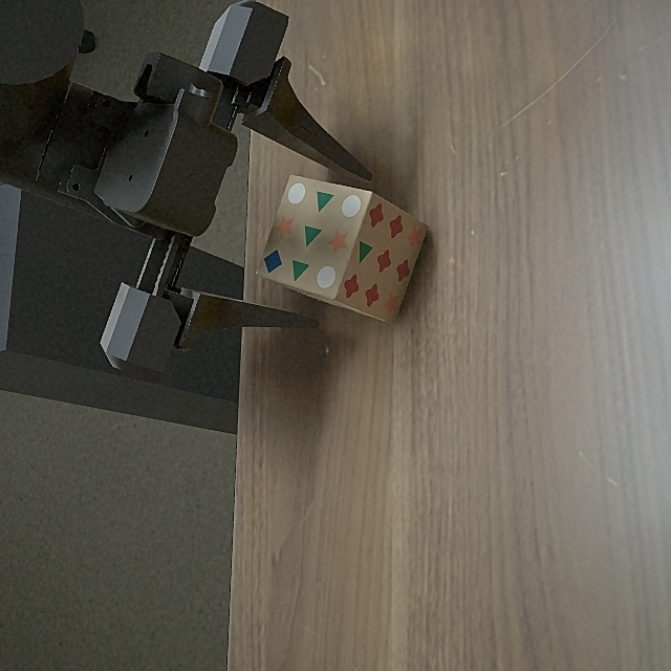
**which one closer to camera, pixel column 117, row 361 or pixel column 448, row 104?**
Pixel column 117, row 361.

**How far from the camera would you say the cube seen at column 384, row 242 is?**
484mm.

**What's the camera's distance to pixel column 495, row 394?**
467mm.

